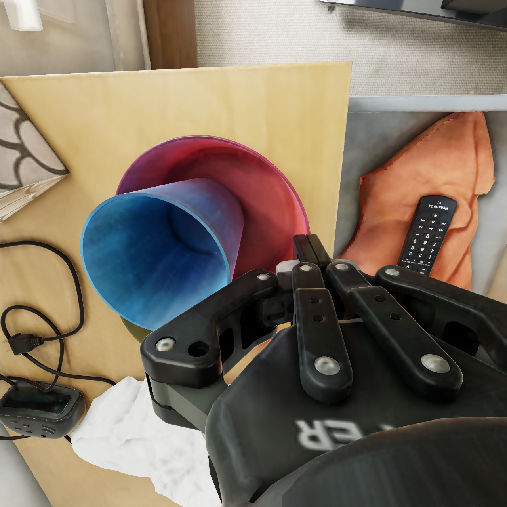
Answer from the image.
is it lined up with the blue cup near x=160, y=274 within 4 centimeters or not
no
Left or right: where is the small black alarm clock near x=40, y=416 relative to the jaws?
left
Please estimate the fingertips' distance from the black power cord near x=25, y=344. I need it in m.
0.37
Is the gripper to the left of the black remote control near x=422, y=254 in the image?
yes
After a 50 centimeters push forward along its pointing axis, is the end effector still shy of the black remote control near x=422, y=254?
no
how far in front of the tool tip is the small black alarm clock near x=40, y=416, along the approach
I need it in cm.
11
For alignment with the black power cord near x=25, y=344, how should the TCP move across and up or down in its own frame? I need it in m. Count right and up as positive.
(-0.30, -0.18)
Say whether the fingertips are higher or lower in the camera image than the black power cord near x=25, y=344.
higher
